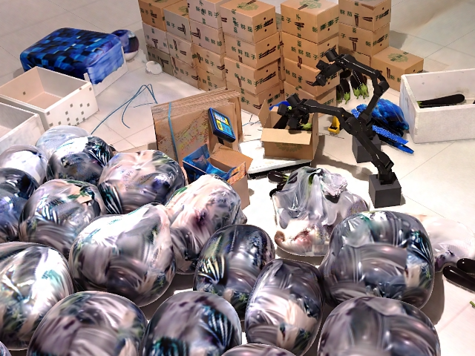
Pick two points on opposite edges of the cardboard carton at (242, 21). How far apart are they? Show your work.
Actual size ~ 35.4 cm
Edge pixels: (222, 21), (275, 21)
Size in pixels = 275 - 222 = 53 px
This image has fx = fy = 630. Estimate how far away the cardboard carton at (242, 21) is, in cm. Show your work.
Distance from the camera = focal length * actual size / size in pixels = 630 * 35.4 / 53 = 420.8 cm
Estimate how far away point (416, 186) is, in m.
3.523
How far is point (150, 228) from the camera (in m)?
2.874
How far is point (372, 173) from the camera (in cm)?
365.8
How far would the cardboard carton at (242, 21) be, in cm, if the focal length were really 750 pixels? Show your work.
Distance from the camera = focal length * actual size / size in pixels = 750 * 35.4 / 53 = 500.9 cm
